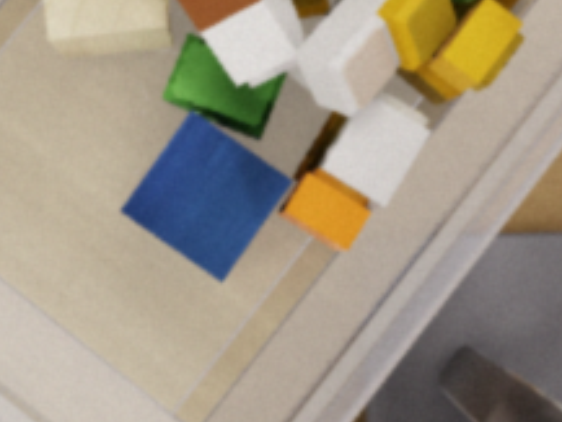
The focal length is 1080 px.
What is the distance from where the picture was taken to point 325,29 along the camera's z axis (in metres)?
0.444

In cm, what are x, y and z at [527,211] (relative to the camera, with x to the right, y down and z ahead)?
(15.6, 0.0, 68.4)

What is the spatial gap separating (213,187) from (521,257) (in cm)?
28.5

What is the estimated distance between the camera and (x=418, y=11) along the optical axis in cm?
43.6

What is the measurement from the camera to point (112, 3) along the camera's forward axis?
44.9 cm

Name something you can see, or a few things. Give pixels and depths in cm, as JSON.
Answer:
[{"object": "blue cube", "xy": [224, 179], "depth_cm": 45.1}, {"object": "white block", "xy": [361, 148], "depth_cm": 45.9}]

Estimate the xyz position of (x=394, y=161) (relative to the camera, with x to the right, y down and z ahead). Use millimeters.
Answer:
(49, -21, 460)

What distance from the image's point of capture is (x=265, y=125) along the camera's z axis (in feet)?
1.586

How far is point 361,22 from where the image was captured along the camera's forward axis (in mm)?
439

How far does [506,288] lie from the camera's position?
2.198ft

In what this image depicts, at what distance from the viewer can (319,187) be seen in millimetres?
456

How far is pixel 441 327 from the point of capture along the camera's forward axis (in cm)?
66.7
